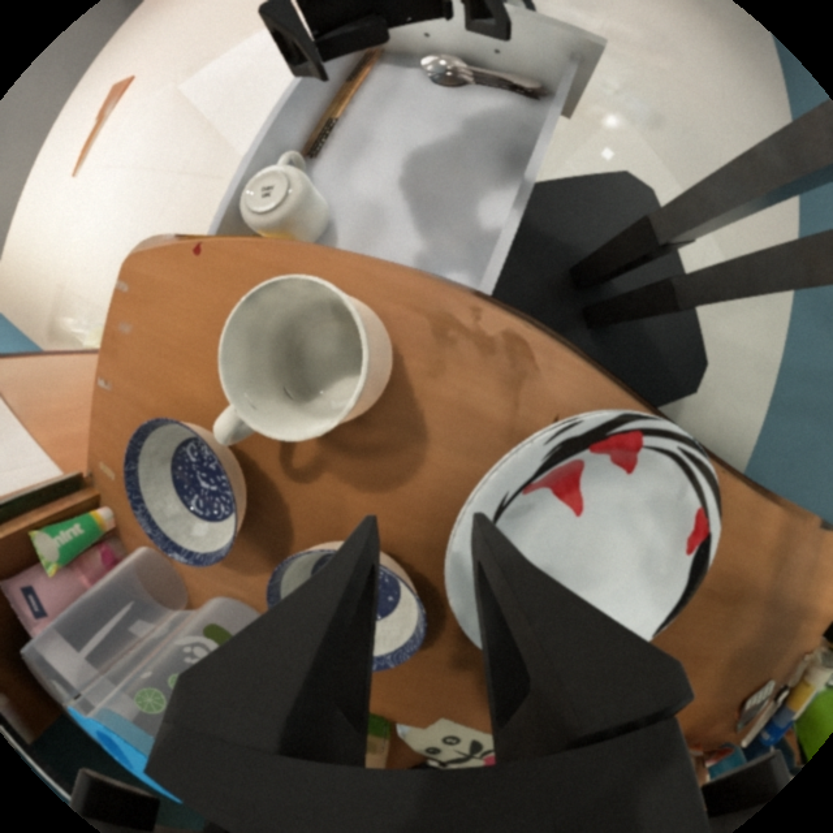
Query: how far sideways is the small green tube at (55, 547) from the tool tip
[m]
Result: Left: 0.365 m
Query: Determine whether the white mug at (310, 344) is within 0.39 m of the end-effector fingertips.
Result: Yes
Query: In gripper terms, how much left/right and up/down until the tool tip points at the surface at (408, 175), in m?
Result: Left: 0.012 m, up: 0.172 m
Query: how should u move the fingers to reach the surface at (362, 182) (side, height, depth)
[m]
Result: Left: 0.070 m, up: 0.164 m, forward: 0.397 m
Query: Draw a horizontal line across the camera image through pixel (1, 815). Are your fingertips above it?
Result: Yes
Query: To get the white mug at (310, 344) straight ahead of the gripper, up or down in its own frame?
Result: Up
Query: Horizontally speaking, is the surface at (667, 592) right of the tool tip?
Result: Yes
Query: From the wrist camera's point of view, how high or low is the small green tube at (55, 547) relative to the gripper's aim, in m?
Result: Down: 0.134 m
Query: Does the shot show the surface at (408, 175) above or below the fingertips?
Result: Above
